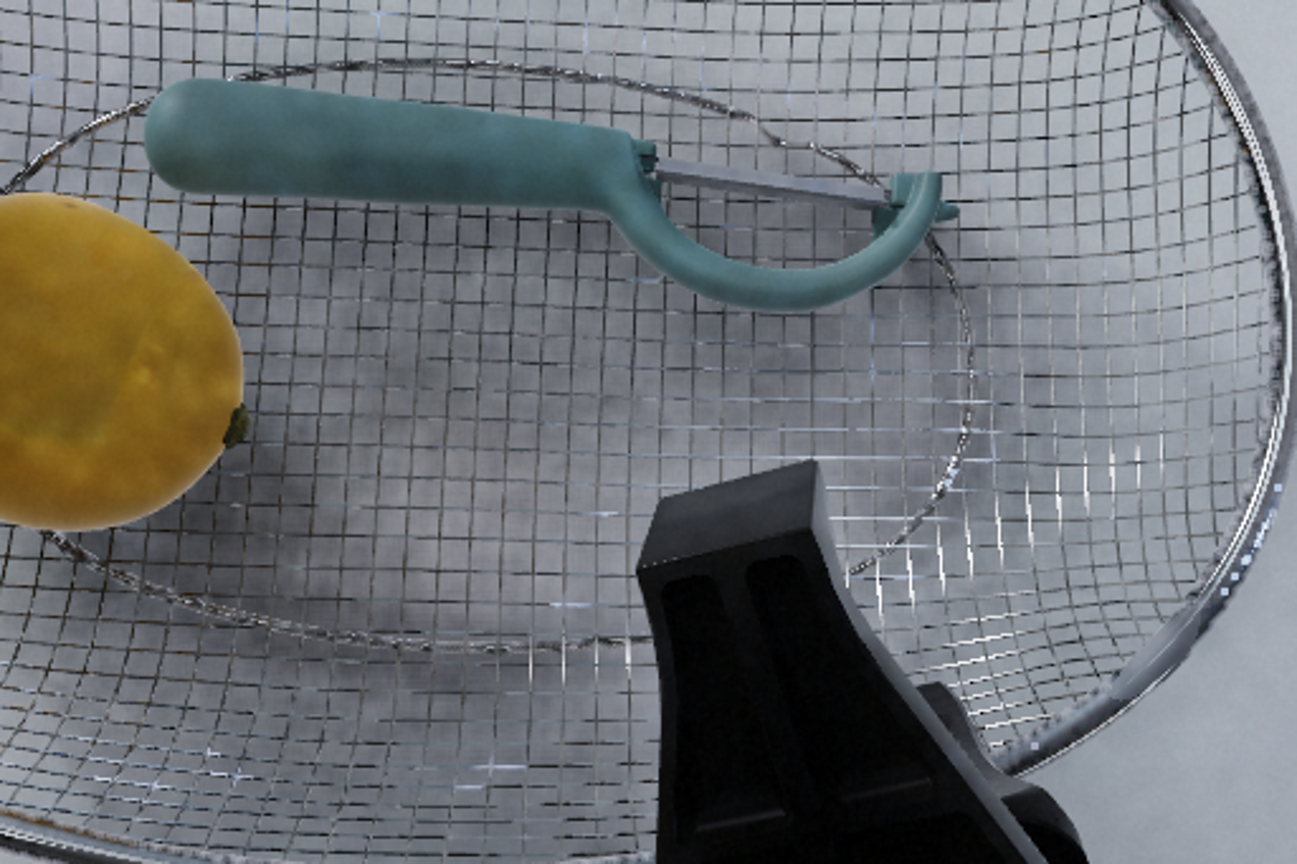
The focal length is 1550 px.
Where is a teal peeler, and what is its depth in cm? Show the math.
Pixel: (267, 127)
Edge pixels: (144, 145), (916, 250)
Size in the image = √((916 - 144)² + (250 - 145)²) = 779 px
Actual size ≈ 15.5 cm
Distance = focal length · actual size / size in the image = 1550 · 15.5 / 779 = 30.8 cm
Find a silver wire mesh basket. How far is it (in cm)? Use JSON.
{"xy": [1285, 371], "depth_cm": 27.7}
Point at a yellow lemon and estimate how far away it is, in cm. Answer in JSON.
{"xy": [117, 388], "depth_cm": 26.0}
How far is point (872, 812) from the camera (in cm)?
17.3
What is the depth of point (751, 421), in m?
0.327
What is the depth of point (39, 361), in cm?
25.5
